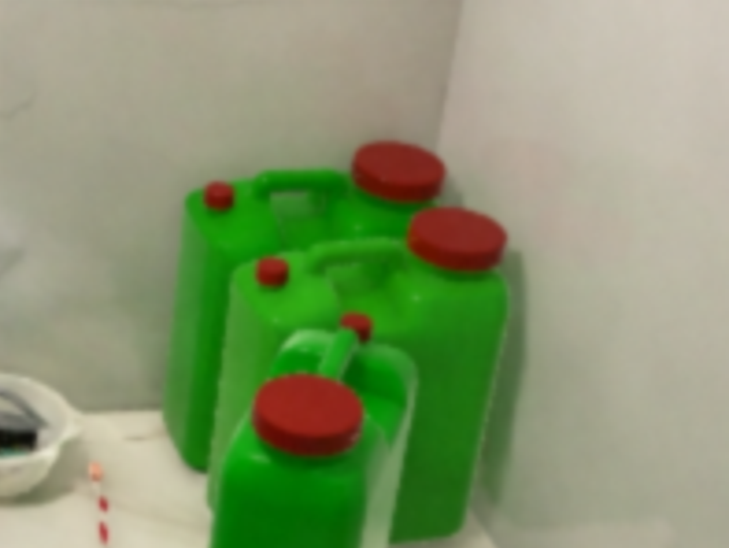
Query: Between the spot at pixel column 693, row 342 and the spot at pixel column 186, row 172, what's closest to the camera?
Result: spot at pixel column 693, row 342
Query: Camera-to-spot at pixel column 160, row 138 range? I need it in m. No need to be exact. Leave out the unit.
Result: 2.8
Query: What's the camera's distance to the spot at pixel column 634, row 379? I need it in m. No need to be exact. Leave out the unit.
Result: 2.4
